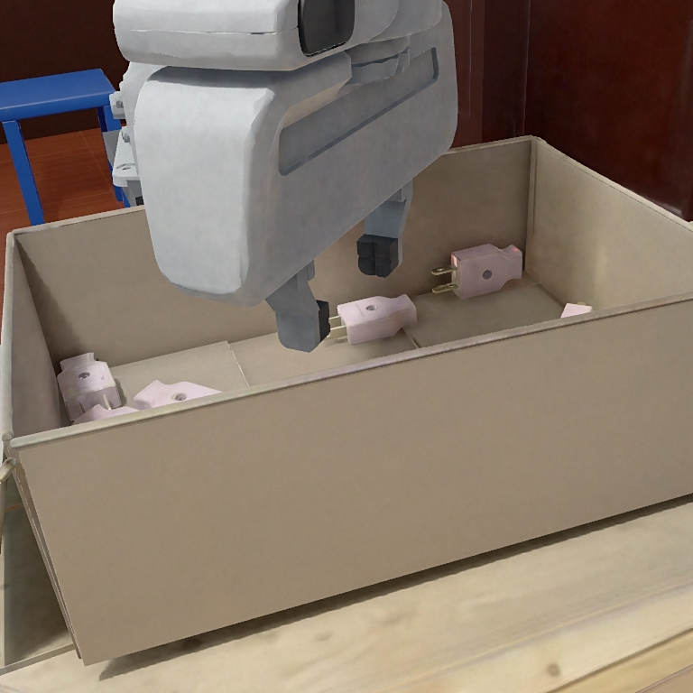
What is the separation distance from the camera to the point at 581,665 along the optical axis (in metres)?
0.294

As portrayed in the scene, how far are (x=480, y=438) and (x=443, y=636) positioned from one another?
0.075m

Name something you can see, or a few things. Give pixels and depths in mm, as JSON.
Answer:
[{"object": "pink plug", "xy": [486, 266], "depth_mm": 505}]

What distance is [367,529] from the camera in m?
0.310

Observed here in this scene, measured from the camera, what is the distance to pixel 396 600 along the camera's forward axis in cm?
32.4

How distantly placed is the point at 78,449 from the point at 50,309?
8.07 inches

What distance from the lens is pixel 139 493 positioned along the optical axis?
0.903 feet

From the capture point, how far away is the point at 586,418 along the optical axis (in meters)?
0.323

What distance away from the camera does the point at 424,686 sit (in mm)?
290

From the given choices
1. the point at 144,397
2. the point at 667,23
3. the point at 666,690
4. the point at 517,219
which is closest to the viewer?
the point at 666,690

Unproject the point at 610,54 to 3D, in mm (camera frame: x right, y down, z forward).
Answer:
(258, -286, 804)

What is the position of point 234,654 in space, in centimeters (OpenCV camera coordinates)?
(-4.2, 11.5, 30.7)

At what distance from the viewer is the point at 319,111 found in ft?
0.968

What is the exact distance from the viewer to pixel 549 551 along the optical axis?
0.341 metres

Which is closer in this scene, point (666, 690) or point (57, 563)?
point (666, 690)

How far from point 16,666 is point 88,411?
0.136 m

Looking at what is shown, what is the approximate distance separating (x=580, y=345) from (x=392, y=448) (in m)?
0.082

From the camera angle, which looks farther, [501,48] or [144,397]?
[501,48]
